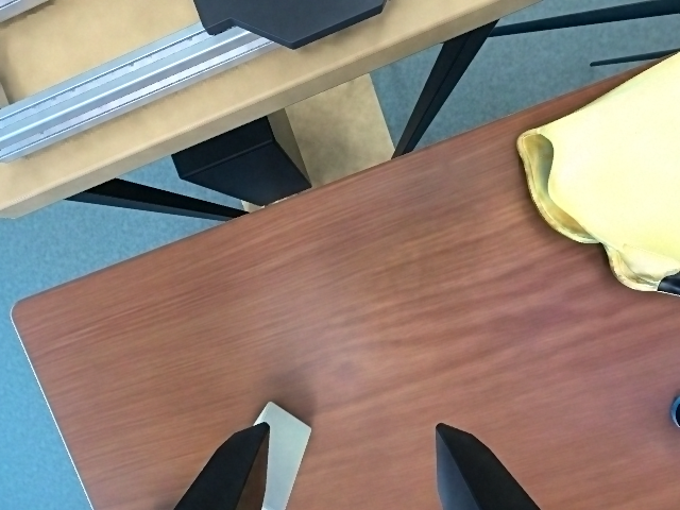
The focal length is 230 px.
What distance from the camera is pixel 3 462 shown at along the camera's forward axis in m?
1.001

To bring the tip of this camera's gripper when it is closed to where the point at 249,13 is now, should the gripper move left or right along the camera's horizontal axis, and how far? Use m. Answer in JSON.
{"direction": "left", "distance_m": 0.061}

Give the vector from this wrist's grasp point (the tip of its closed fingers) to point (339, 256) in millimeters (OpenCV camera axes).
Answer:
(-4, -61, 84)

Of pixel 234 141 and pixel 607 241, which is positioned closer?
pixel 607 241

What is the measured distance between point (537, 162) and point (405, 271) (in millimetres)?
102

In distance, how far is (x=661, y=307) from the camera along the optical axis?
0.484 ft

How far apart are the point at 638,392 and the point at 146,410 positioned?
34.1cm

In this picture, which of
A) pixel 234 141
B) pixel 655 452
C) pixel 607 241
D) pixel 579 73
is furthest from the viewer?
pixel 579 73

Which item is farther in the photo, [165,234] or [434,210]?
[165,234]

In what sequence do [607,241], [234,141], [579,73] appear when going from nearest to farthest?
[607,241] < [234,141] < [579,73]

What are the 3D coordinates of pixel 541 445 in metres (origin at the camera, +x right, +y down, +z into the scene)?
(0.136, 0.129, 0.158)

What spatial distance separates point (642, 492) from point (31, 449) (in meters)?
1.847

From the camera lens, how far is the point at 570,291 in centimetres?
15.0

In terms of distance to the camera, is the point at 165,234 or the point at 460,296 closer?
the point at 460,296

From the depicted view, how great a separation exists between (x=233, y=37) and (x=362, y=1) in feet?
0.280

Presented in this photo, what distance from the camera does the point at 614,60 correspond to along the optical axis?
62.2cm

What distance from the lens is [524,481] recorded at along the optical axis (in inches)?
6.32

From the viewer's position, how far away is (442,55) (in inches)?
10.63

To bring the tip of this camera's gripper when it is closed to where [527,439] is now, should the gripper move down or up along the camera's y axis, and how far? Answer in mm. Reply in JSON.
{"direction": "down", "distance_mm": 63}

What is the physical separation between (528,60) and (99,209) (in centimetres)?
161.8

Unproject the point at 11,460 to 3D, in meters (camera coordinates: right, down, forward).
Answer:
(-1.406, 0.879, 0.998)

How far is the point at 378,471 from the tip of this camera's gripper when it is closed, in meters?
0.133

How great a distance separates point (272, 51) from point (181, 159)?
0.285 m

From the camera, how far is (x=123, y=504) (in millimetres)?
181

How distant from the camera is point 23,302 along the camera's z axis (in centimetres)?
17.5

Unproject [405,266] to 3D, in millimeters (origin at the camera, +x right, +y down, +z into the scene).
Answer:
(44, 7, 155)

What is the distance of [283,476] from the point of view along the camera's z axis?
0.129 m
